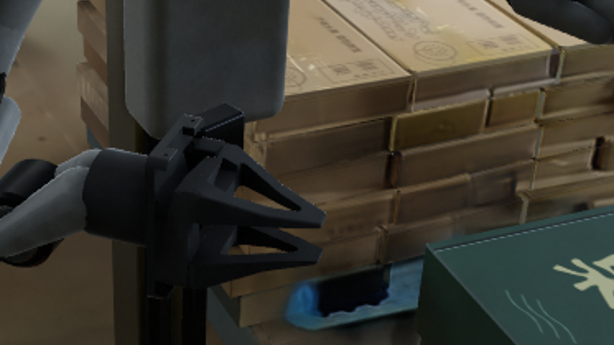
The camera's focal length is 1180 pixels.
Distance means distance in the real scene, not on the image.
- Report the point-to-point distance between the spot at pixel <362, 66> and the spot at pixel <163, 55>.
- 99 cm
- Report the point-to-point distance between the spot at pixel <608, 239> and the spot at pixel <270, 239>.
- 21 cm
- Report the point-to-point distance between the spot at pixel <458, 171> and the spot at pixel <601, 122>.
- 34 cm
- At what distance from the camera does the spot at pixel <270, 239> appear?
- 74 cm
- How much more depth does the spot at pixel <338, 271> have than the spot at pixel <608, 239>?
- 152 cm
